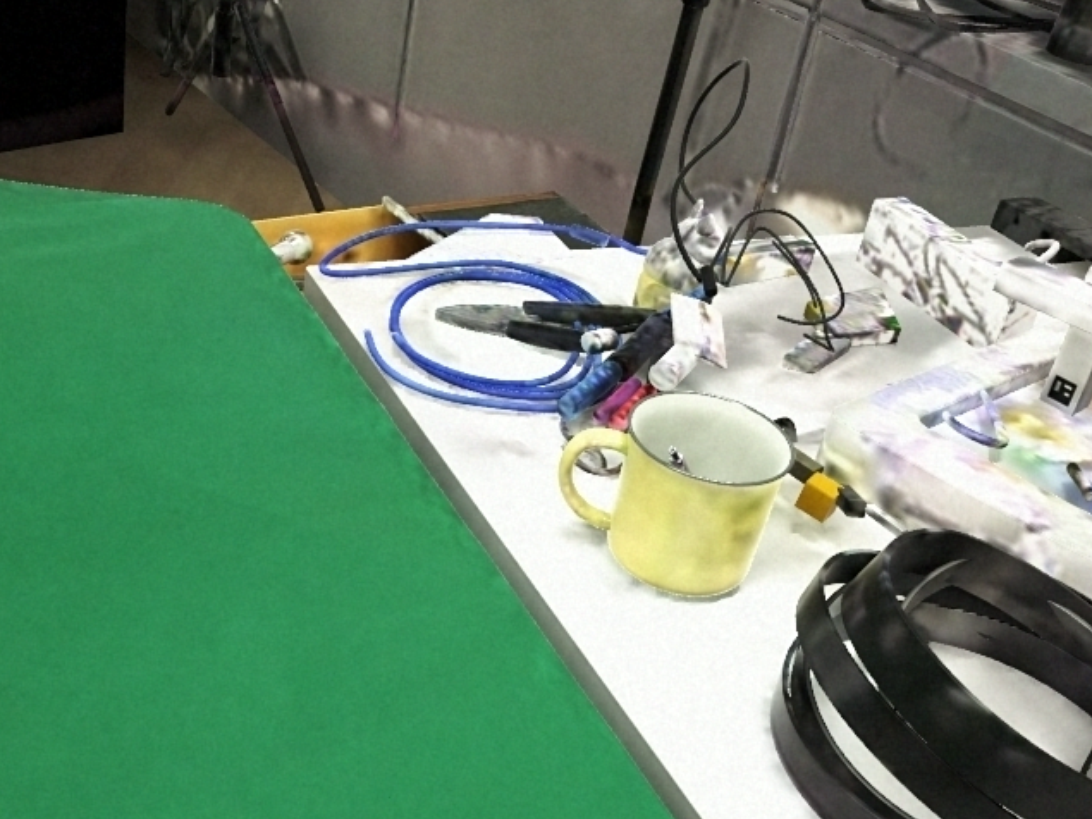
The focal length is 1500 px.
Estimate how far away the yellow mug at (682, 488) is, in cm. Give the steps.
Physical size ~ 11.9 cm
Edges: (569, 441), (765, 523)
Apparent size = sqrt((765 - 569)**2 + (523 - 441)**2) = 212 px
Distance = focal length * physical size / apparent size = 1500 * 11.9 / 212 = 84.2 cm
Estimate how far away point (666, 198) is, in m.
2.214
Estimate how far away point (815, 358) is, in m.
1.115
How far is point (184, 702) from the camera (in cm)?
69.6
